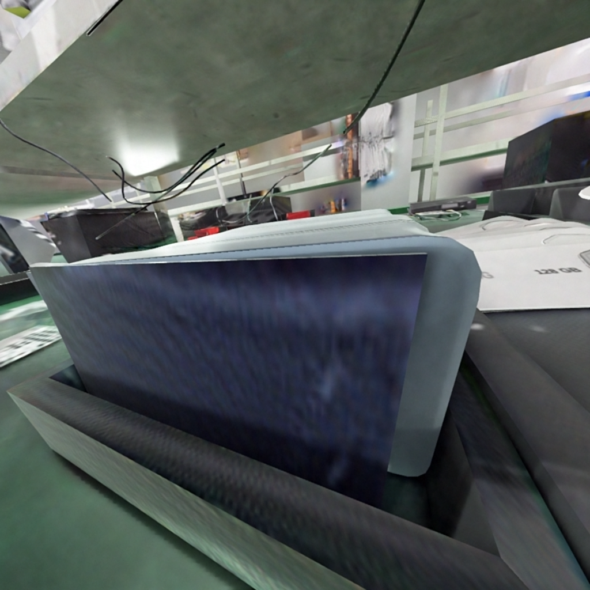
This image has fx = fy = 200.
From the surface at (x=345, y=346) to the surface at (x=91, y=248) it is 144.6 cm.
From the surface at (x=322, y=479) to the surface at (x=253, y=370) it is 4.3 cm.
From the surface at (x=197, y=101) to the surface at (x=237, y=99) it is 10.7 cm.
